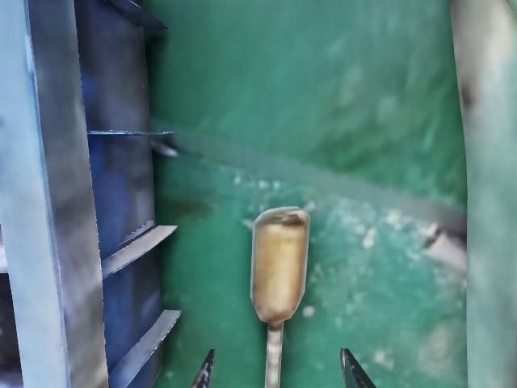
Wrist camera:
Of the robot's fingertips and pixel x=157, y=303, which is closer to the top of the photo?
Pixel x=157, y=303 is closer to the top edge than the robot's fingertips.
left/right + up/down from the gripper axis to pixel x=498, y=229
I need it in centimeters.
Move the gripper 10.5 cm right and 2.7 cm up.
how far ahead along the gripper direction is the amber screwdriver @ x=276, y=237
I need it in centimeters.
Approximately 4.4 cm.
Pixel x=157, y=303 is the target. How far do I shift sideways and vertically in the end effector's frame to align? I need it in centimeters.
The in-plane displacement from the gripper axis to pixel x=157, y=303 amounts to 6.7 cm left and 3.4 cm down.
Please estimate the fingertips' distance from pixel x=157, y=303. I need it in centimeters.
That's about 10.2 cm.
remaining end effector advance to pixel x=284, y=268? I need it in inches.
That'd be 1.7 in.
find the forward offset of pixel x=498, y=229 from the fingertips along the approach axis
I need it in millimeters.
Approximately 45 mm.
